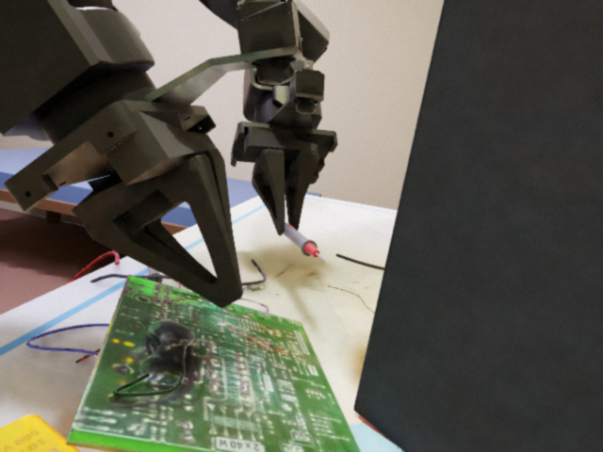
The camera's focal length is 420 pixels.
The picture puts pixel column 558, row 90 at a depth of seventeen centimetres.
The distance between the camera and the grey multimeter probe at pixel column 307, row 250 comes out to thirty-four centimetres.
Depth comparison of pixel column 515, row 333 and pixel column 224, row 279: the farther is pixel column 224, row 279.
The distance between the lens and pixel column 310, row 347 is thirty centimetres.
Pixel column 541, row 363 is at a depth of eighteen centimetres.
